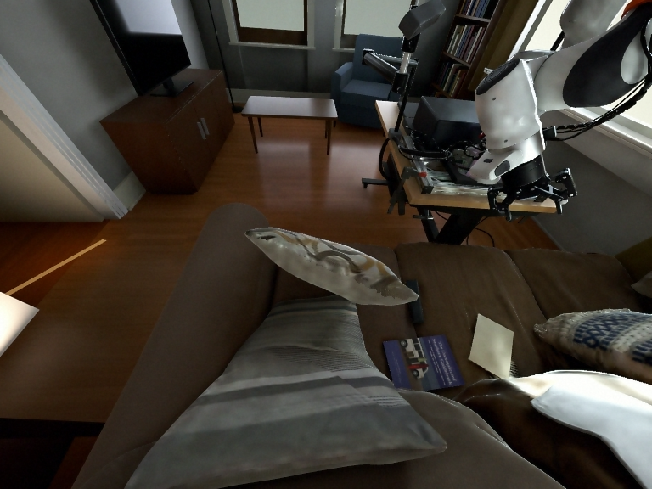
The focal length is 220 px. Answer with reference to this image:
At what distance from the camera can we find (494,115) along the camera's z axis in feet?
1.373

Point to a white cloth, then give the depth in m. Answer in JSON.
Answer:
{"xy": [609, 410], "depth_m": 0.391}

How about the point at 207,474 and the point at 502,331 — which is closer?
the point at 207,474

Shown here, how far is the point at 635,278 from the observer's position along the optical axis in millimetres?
1020

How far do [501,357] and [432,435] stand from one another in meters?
0.641

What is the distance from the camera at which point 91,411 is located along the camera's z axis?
949 mm

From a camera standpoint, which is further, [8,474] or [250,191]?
[250,191]

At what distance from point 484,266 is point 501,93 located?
78.4cm

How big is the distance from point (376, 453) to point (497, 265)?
1009mm

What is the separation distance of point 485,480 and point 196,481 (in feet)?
1.211

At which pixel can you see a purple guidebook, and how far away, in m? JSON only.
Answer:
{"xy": [423, 361], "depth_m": 0.724}

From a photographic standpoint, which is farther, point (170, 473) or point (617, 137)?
point (617, 137)

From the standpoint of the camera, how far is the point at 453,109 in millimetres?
1034

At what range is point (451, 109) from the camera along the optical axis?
103.1cm

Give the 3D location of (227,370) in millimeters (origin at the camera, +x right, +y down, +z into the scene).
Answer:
(-208, 267, 464)

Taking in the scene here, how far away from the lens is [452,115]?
0.974 meters

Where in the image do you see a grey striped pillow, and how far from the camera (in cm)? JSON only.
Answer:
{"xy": [311, 389], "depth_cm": 38.4}

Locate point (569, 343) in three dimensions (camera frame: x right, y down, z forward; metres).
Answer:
(0.796, 0.324, 0.717)

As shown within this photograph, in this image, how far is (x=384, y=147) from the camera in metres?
1.284

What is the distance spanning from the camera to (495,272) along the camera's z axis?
95.5 centimetres
